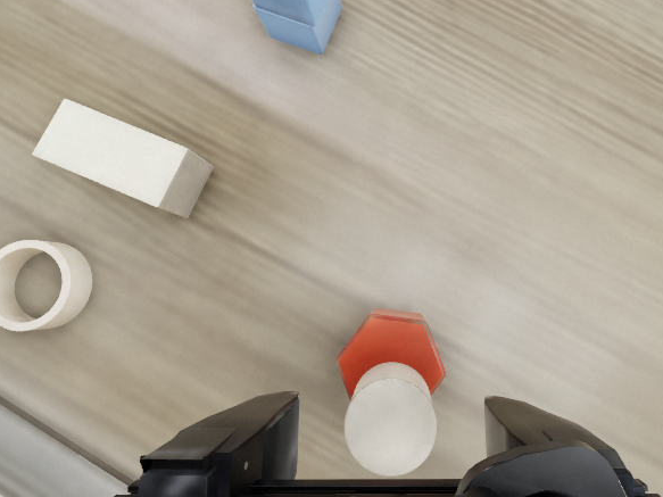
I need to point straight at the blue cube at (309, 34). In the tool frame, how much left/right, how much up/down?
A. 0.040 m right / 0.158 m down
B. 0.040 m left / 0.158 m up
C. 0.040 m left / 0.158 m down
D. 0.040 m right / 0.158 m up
B.
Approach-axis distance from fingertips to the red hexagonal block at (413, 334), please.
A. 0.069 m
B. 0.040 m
B.
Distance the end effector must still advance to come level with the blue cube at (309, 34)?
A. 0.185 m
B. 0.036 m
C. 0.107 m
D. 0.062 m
D.
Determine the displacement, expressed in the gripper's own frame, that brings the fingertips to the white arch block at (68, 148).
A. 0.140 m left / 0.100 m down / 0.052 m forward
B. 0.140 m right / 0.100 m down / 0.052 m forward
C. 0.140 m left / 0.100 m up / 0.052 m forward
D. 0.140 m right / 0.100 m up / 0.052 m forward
C.
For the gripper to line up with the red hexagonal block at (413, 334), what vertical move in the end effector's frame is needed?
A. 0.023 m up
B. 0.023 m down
A.
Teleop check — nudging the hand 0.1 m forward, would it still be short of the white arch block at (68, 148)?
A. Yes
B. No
B.
